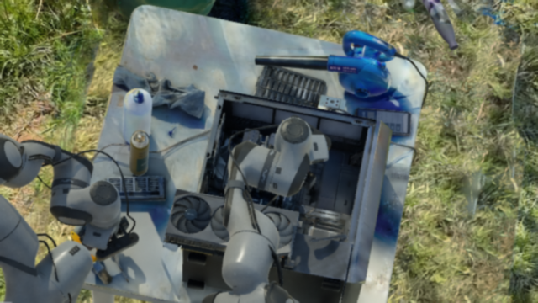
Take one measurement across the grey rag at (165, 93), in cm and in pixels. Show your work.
Actual size ≈ 27.3 cm
Opposite edges: (112, 78), (204, 104)
Size in the image = sqrt((204 - 112)^2 + (104 - 78)^2) = 96 px
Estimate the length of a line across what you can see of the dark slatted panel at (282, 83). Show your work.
Actual size ≈ 18.9 cm
Opposite edges: (258, 79), (323, 92)
Size in the image = sqrt((323 - 258)^2 + (92 - 79)^2) = 66 px
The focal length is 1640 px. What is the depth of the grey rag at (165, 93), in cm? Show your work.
Depth = focal length * actual size / size in the image = 1640 * 27.3 / 96 = 466.4 cm
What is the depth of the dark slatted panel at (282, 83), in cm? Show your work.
Depth = focal length * actual size / size in the image = 1640 * 18.9 / 66 = 469.6 cm
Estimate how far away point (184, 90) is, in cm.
468.2
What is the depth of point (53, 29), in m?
5.519
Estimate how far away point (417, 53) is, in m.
5.598
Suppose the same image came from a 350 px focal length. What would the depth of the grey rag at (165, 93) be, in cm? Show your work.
Depth = focal length * actual size / size in the image = 350 * 27.3 / 96 = 99.5 cm
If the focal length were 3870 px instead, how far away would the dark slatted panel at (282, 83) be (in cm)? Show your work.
Depth = focal length * actual size / size in the image = 3870 * 18.9 / 66 = 1108.2 cm
